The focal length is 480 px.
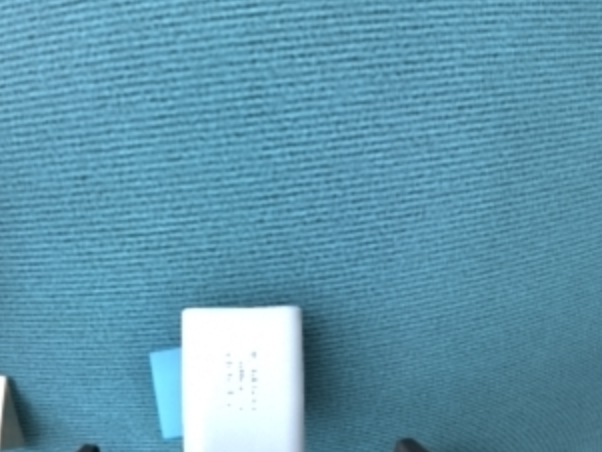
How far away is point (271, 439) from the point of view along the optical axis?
11.5 cm

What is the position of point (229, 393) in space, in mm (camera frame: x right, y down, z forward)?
(-17, 42, 116)

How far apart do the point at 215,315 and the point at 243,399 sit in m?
0.02

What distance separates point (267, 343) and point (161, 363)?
44 millimetres

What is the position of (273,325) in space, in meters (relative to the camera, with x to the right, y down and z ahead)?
(-0.007, 0.025, 0.121)

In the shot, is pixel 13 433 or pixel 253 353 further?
pixel 13 433

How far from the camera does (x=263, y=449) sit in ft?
0.38

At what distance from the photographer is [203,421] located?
0.375ft

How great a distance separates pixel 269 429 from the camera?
11.6cm

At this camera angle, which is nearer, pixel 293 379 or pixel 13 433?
pixel 293 379

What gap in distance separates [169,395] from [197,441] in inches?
1.23

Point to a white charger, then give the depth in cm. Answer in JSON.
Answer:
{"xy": [245, 397], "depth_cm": 11.7}

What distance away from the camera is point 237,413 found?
0.12 meters

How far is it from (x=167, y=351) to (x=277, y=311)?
0.151 feet

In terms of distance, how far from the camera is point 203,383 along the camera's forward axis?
11.6 centimetres

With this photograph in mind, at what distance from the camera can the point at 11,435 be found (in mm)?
146

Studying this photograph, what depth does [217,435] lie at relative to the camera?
11.4cm
